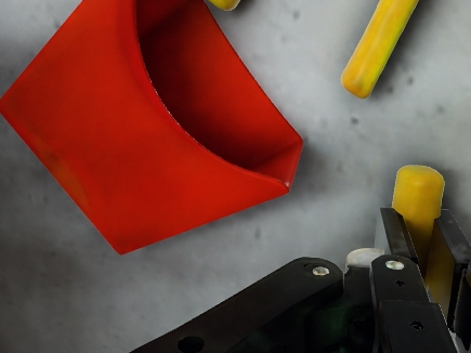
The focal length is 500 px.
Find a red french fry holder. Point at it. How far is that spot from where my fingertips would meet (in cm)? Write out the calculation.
Where the fingertips would meet: at (409, 233), depth ≈ 16.7 cm
Red french fry holder: at (171, 135), depth ≈ 13.3 cm
Forward = object depth - fingertip depth = 13.3 - 16.7 = -3.4 cm
Right of the fingertips ≈ -7.2 cm
Down from the fingertips ≈ -3.1 cm
Distance = √(forward² + right² + down²) = √((-3.4)² + (-7.2)² + (-3.1)²) = 8.5 cm
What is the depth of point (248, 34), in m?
0.156
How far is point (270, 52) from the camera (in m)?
0.157
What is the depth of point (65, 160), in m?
0.147
